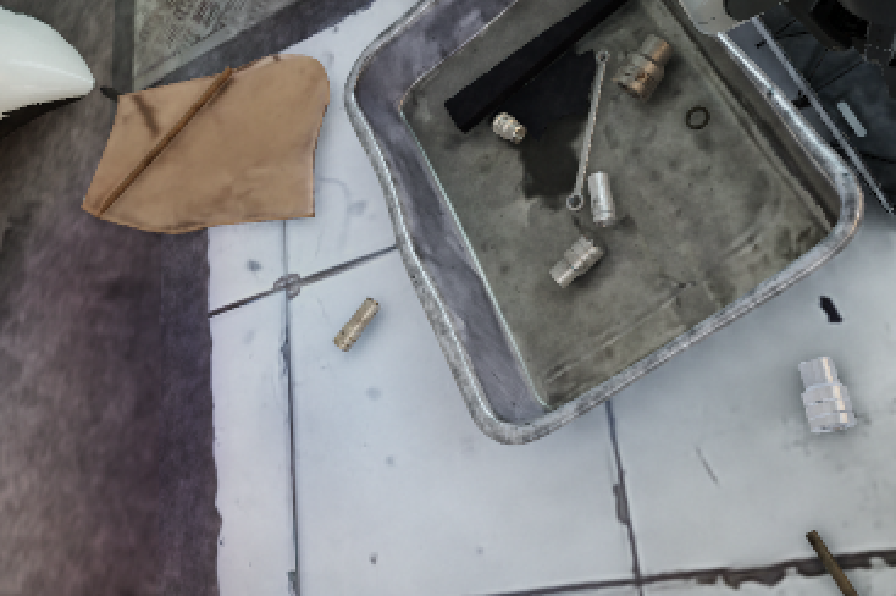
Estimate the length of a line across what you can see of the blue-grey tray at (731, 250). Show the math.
True span ≈ 30.1 cm
Edges: (415, 292), (733, 41)
Apparent span = √((733 - 415)² + (292 - 41)²) = 405 px
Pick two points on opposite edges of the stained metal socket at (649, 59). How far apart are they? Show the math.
True span ≈ 4.7 cm
Edges: (627, 93), (663, 39)
Apparent span = √((663 - 627)² + (93 - 39)²) = 65 px
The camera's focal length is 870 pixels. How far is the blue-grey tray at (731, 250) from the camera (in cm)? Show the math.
Distance = focal length × true span / apparent span = 870 × 30.1 / 405 = 64.7 cm
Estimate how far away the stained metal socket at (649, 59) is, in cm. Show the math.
Distance = focal length × true span / apparent span = 870 × 4.7 / 65 = 62.9 cm
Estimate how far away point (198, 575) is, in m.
0.809
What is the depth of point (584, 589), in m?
0.606
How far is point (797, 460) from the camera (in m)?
0.552
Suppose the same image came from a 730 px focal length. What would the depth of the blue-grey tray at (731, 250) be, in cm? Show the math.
Distance = focal length × true span / apparent span = 730 × 30.1 / 405 = 54.3 cm
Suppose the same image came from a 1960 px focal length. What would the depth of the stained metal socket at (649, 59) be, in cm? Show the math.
Distance = focal length × true span / apparent span = 1960 × 4.7 / 65 = 141.7 cm
